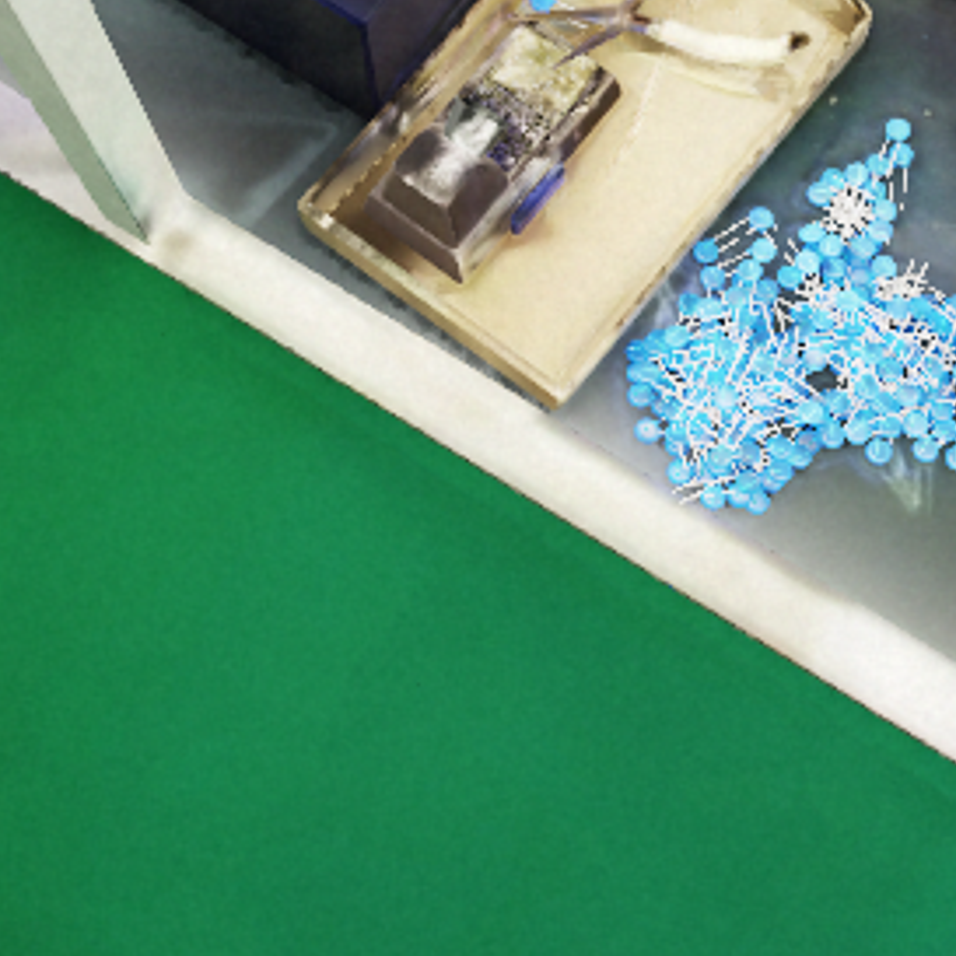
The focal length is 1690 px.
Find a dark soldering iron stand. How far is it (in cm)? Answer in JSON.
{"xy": [435, 187], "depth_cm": 89.9}
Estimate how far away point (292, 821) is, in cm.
88.3
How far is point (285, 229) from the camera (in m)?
0.971
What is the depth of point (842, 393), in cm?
92.5
